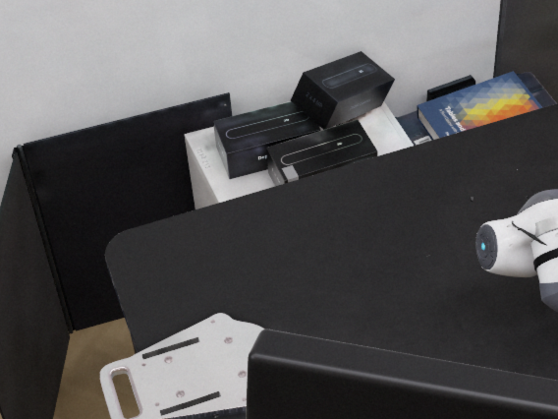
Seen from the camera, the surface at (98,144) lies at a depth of 2.7 m.
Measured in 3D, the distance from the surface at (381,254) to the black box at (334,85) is 0.5 m.
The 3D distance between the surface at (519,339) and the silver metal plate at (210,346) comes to 0.5 m.
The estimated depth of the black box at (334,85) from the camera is 2.6 m.
